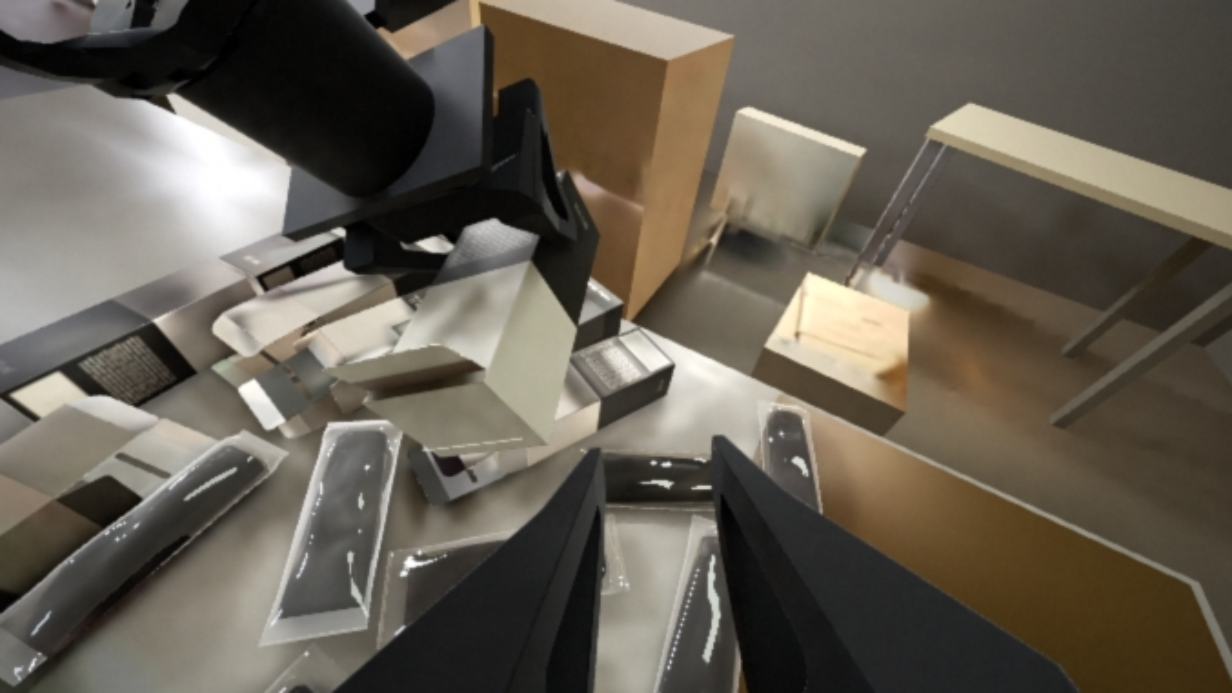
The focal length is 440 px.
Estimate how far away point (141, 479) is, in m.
0.331
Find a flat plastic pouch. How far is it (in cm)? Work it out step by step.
Pixel: (226, 479)
Endpoints: (106, 529), (144, 578)
Span in pixels = √((144 - 106)² + (578 - 529)²) = 62 px
Real span ≈ 4.1 cm
Depth = focal length · real span / span in pixels = 440 · 4.1 / 62 = 29.1 cm
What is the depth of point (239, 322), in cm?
38.8
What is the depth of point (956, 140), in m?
1.406
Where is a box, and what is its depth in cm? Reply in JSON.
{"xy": [131, 344], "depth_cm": 34.9}
